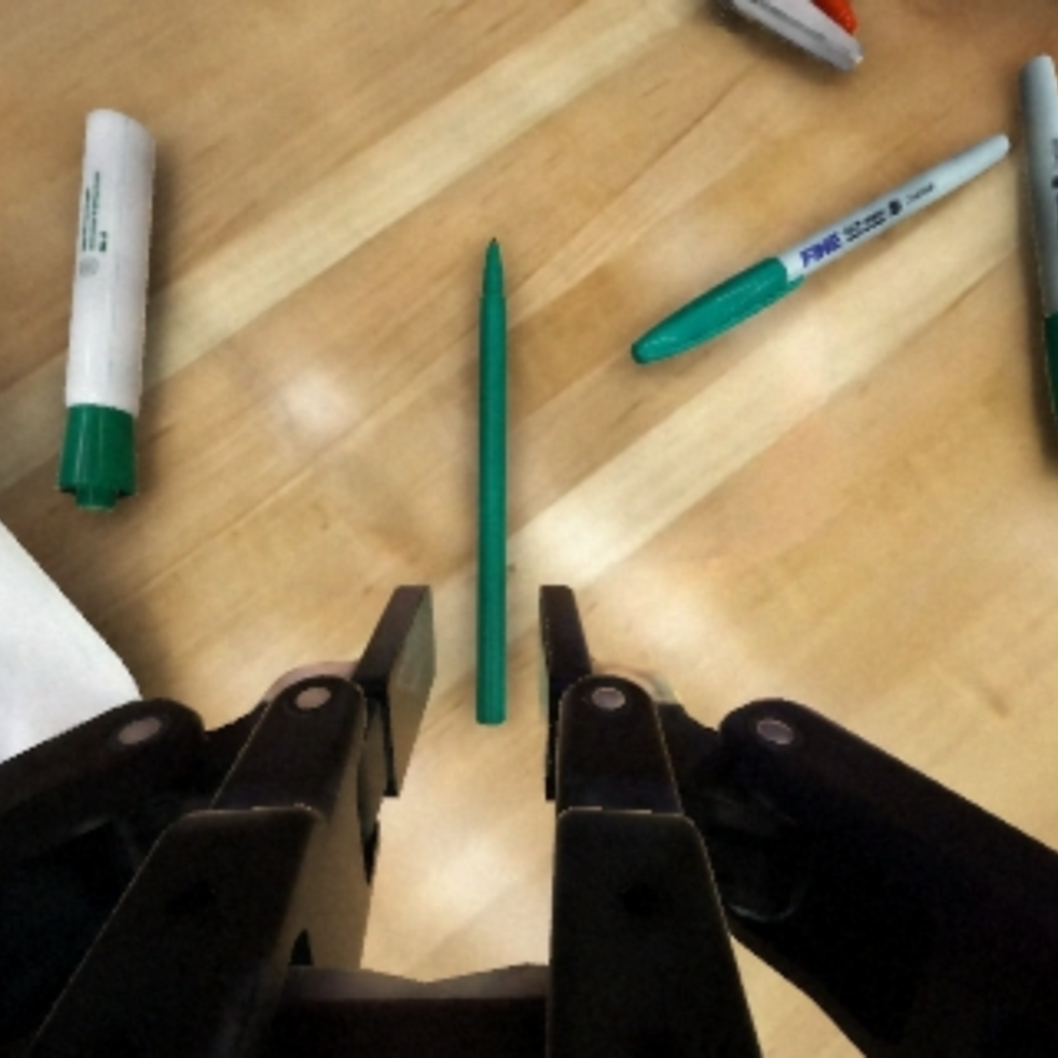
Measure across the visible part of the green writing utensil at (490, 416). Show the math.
Actual size ≈ 14.4 cm
Opposite edges: (490, 242), (490, 724)
Size in pixels = 724 - 242 = 482 px
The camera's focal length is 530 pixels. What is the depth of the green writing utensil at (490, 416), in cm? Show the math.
Depth = focal length · actual size / size in pixels = 530 · 14.4 / 482 = 15.8 cm
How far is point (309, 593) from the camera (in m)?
0.16
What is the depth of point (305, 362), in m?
0.17
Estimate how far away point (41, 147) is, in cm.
17.5
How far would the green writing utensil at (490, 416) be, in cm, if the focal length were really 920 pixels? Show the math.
Depth = focal length · actual size / size in pixels = 920 · 14.4 / 482 = 27.5 cm
